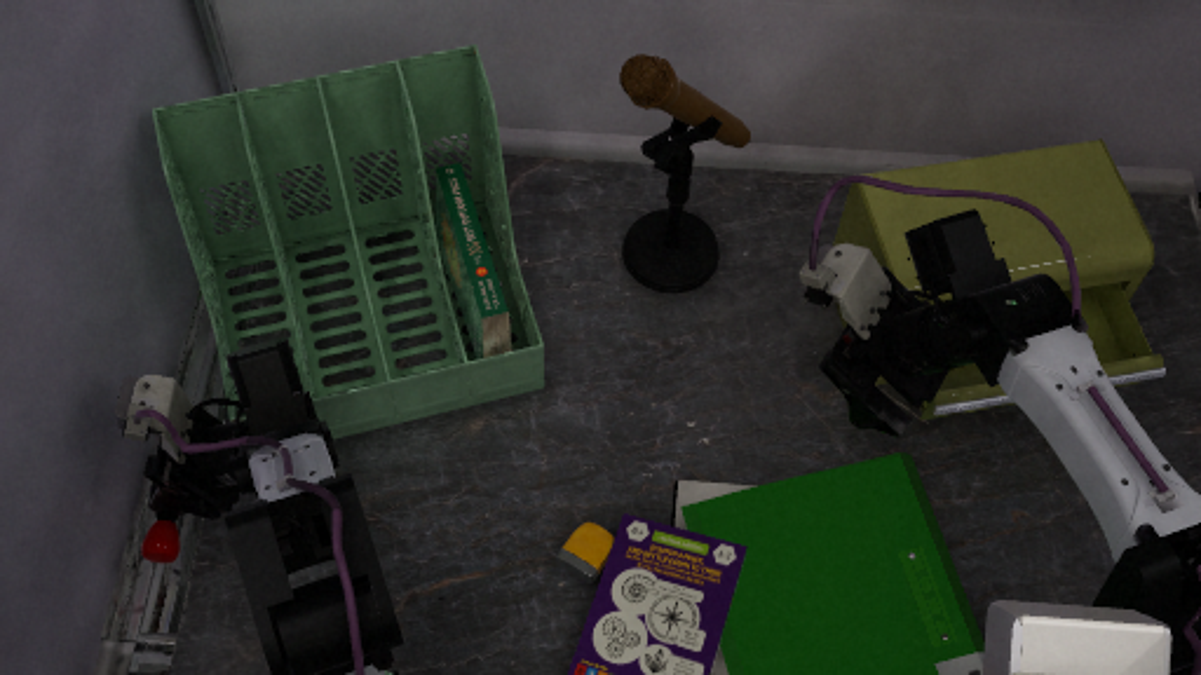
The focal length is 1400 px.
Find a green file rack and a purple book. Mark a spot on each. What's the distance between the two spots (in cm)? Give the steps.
Green file rack: at (193, 151), depth ≈ 142.0 cm
Purple book: at (686, 575), depth ≈ 138.0 cm
Difference in the image plane ≈ 65.5 cm
Depth difference = 142.0 − 138.0 = 4.0 cm
Total distance = √(difference in the image plane² + depth difference²) = √(65.5² + 4.0²) = 65.6 cm
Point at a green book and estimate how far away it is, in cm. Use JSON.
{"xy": [472, 275], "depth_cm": 143.3}
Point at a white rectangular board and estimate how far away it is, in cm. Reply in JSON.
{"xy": [700, 493], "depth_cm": 145.4}
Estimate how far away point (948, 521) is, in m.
1.452
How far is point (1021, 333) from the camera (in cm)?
104.2
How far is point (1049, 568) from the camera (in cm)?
142.8
